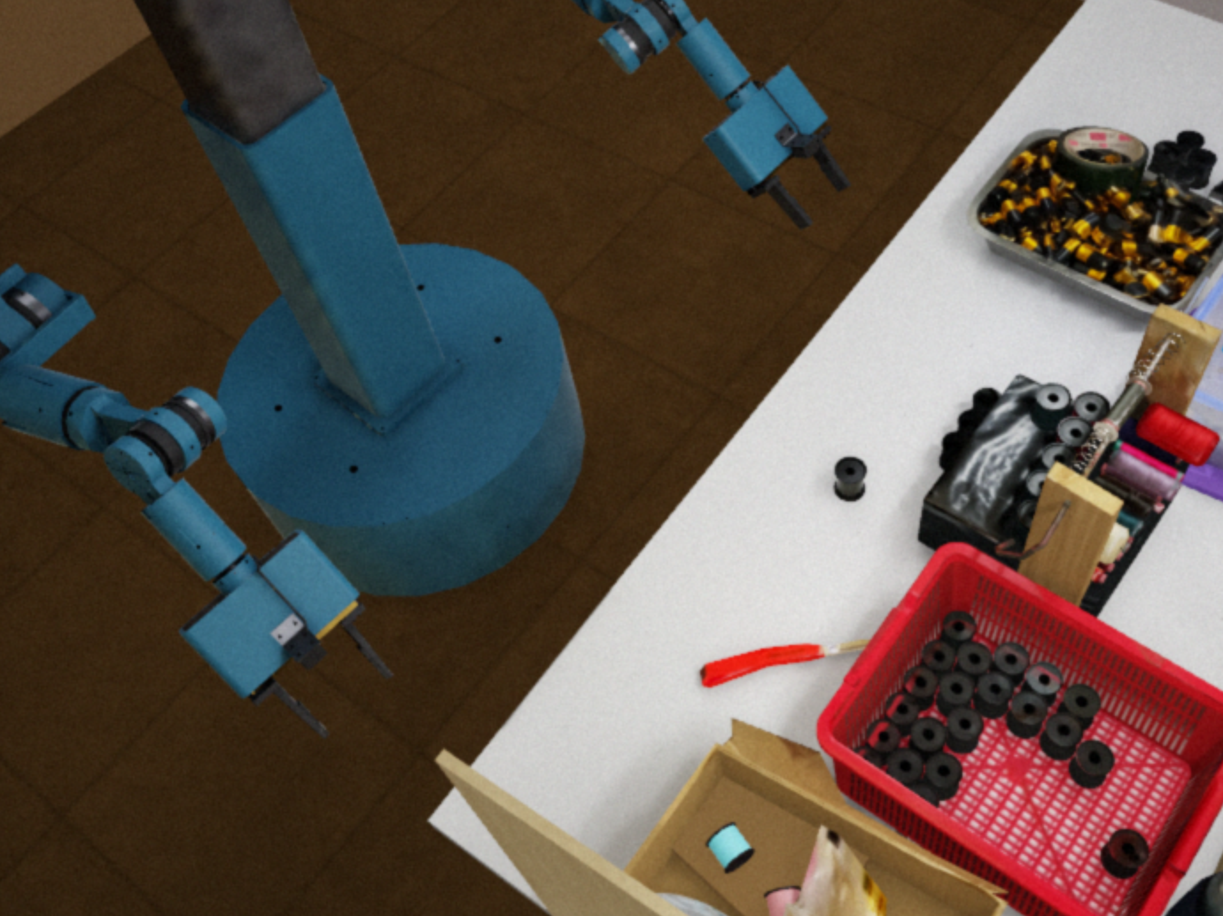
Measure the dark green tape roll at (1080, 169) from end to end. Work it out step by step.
Real span ≈ 9.1 cm
Edges: (1052, 158), (1141, 180)
Span in pixels = √((1141 − 1052)² + (180 − 158)²) = 92 px
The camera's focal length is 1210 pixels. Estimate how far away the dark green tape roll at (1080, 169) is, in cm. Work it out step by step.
Depth = focal length × real span / span in pixels = 1210 × 9.1 / 92 = 119.7 cm
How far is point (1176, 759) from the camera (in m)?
1.003
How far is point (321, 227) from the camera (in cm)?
154.4
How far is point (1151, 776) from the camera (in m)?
0.997
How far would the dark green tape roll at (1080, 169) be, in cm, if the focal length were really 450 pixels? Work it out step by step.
Depth = focal length × real span / span in pixels = 450 × 9.1 / 92 = 44.5 cm
